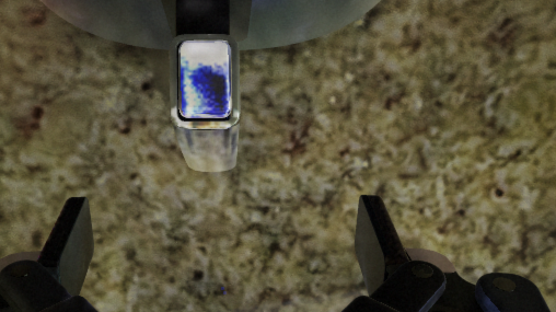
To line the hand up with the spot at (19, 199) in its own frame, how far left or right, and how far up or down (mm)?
left: 145mm, down: 103mm
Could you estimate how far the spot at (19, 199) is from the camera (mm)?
411mm
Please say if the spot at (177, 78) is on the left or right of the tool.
left
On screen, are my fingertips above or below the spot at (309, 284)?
above
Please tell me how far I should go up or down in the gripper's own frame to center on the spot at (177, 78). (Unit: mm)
up: 20mm
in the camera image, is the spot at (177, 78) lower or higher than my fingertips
higher
